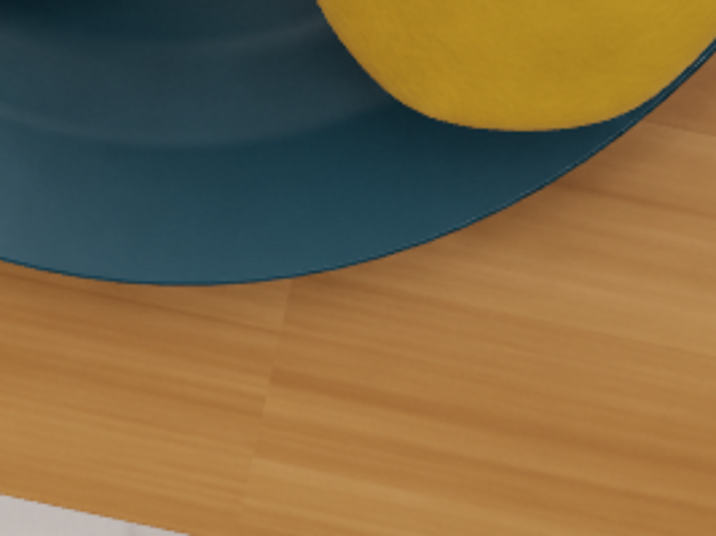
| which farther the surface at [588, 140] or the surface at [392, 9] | the surface at [588, 140] |
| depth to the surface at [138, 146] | 9.1 inches |
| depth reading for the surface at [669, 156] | 9.6 inches |
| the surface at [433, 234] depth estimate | 9.0 inches |
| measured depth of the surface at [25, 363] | 10.0 inches |
